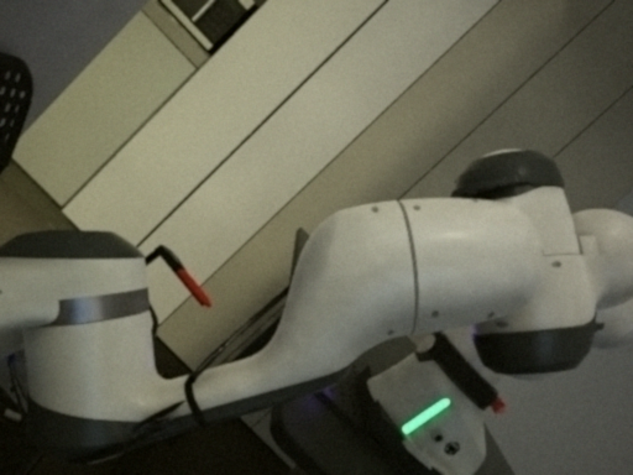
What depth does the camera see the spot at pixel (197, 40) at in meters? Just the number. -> 2.23
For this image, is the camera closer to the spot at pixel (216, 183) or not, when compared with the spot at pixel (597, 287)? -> nope
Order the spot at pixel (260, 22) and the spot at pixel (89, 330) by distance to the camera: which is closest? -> spot at pixel (89, 330)
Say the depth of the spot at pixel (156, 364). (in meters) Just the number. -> 2.11
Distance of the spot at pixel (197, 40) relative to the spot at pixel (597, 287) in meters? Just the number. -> 2.02
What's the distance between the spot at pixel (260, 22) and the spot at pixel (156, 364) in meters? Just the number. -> 1.31
